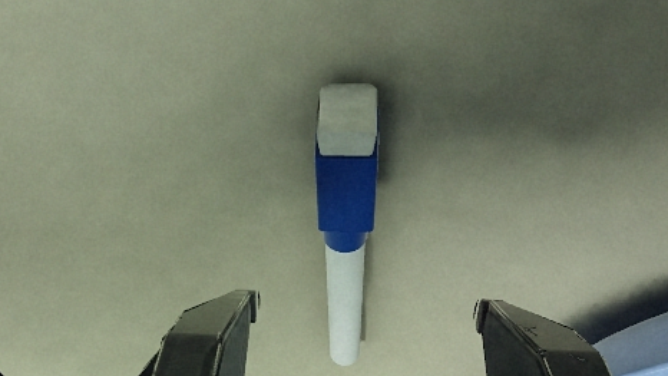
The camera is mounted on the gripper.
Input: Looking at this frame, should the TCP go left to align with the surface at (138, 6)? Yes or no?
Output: Yes
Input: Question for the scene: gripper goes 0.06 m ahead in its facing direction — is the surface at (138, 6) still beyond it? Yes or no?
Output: No
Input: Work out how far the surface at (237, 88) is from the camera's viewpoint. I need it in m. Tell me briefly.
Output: In this image, the depth of the surface at (237, 88) is roughly 0.143 m.
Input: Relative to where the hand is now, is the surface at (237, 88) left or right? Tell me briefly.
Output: Compared with the jaws, the surface at (237, 88) is off to the left.
